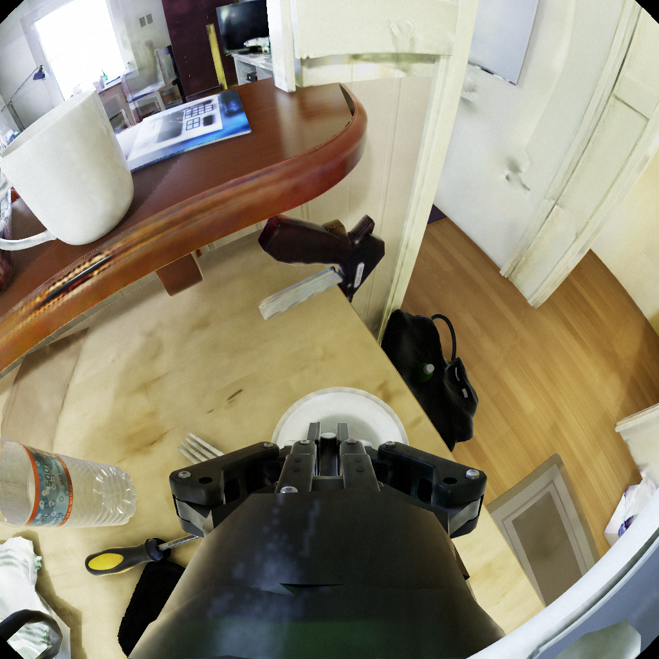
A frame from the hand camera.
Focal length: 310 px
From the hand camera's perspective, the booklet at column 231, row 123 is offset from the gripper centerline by 0.275 metres up.
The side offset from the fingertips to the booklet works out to 0.096 metres left.
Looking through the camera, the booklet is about 0.249 metres away.
